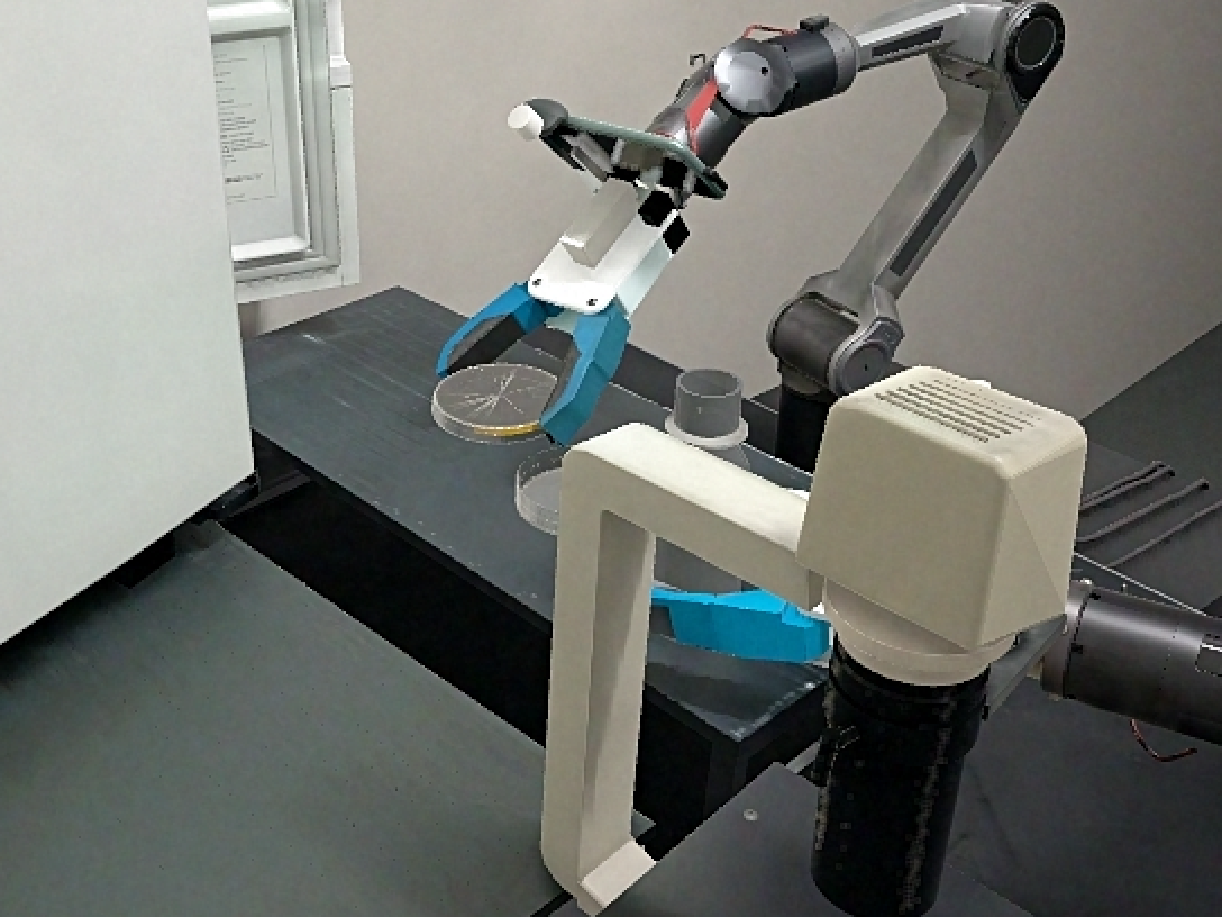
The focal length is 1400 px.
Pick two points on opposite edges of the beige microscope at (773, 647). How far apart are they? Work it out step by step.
Physical size ≈ 18.5 cm
Edges: (553, 636), (1037, 662)
Size in pixels = √((1037 - 553)² + (662 - 636)²) = 485 px
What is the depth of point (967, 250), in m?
2.214
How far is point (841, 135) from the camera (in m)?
1.862
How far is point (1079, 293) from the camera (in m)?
2.566
